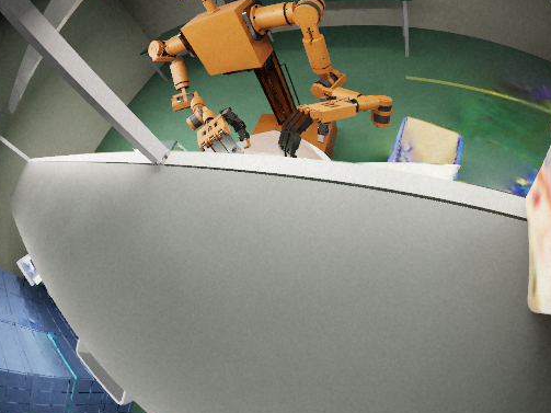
The camera depth at the spot at pixel [90, 243] is 52.1 cm.
The real-world distance between the spot at pixel [90, 243] and the spot at pixel [508, 201] is approximately 89.1 cm.
Comparing the spot at pixel [90, 256] with the spot at pixel [508, 201], the nearer to the camera is the spot at pixel [508, 201].
Comparing the spot at pixel [391, 373] with the spot at pixel [183, 305], the nearer to the camera is the spot at pixel [391, 373].
Checking the spot at pixel [181, 387] against the spot at pixel [479, 284], the farther from the camera turns out to be the spot at pixel [181, 387].
distance from the spot at pixel [90, 256] to the spot at pixel [181, 387] is roughly 41.6 cm
